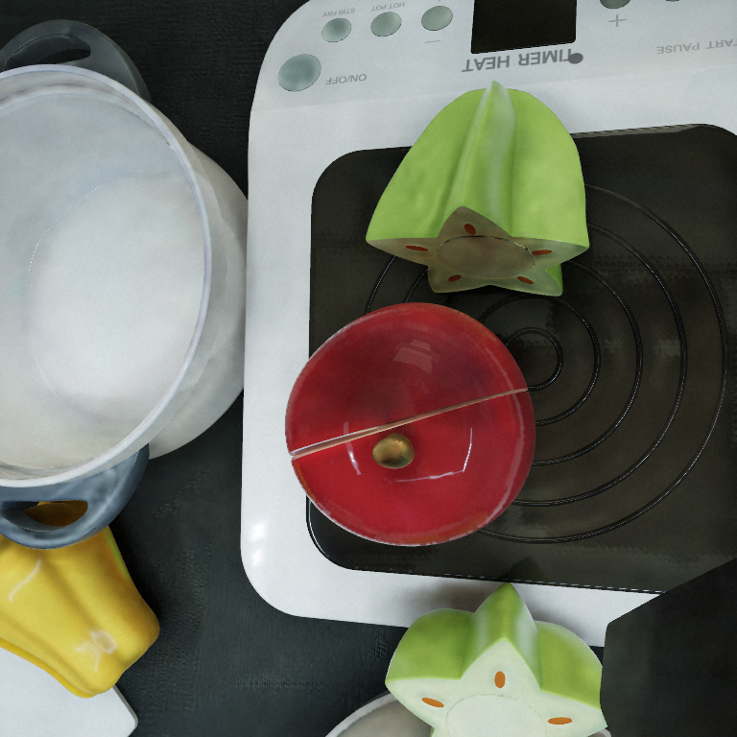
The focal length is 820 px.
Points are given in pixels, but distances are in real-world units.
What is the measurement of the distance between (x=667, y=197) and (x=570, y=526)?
0.276 feet

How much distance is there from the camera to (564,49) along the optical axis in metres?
0.212

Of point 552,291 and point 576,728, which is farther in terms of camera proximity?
point 552,291

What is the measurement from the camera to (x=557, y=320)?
0.207 metres

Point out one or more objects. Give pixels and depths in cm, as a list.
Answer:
- red apple [393,501]: 16.4 cm

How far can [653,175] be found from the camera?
202mm

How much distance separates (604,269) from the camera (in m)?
0.204

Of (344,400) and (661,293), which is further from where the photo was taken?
(661,293)

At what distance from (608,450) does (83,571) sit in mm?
155

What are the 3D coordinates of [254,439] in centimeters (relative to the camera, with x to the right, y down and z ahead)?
(-3.2, 2.0, 23.0)

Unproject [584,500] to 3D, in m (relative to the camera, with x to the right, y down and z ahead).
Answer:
(0.053, 0.033, 0.203)

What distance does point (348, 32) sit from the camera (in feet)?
0.768

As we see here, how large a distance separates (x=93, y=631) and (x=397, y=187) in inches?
6.24

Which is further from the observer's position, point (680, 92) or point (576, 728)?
point (680, 92)

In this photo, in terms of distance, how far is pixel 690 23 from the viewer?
20.5cm

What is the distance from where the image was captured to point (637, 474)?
20.0 centimetres

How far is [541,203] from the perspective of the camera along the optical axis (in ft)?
0.585
